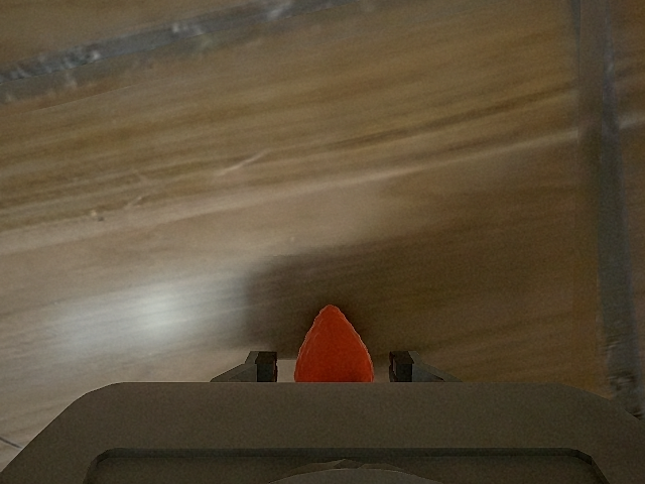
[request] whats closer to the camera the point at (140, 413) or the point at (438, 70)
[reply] the point at (140, 413)
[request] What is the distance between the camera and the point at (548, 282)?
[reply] 19.4 centimeters
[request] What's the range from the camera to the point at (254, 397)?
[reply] 12.5 centimeters
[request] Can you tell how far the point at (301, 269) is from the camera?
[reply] 19.3 centimeters
